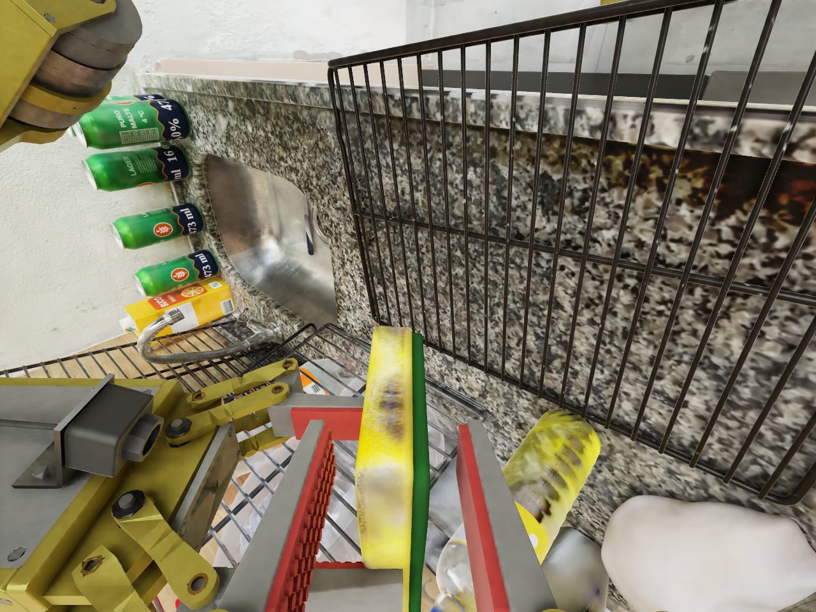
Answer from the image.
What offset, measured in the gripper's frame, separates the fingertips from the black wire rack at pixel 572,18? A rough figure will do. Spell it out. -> Nine centimetres right / sixteen centimetres up / fourteen centimetres forward.
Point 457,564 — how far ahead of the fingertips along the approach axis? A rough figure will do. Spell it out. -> Seven centimetres.
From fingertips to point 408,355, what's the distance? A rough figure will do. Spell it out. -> Three centimetres.
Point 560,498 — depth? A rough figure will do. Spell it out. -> Twenty-nine centimetres.
